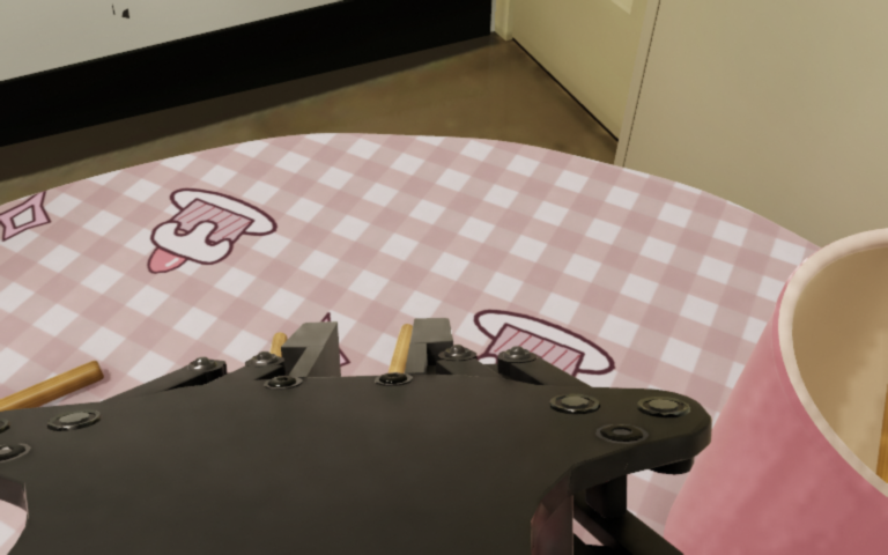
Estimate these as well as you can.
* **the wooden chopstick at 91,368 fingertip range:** 6.5 inches
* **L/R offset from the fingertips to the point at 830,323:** Right by 4.6 inches
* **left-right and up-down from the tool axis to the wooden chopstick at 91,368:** Left by 4.5 inches, down by 1.5 inches
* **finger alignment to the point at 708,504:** Right by 3.2 inches, down by 1.8 inches
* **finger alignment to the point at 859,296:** Right by 4.7 inches, up by 0.2 inches
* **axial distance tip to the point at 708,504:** 1.0 inches
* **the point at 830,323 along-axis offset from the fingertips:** 1.6 inches
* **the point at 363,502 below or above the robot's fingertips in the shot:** Below
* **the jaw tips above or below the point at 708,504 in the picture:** Above
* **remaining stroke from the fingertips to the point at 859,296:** 1.4 inches
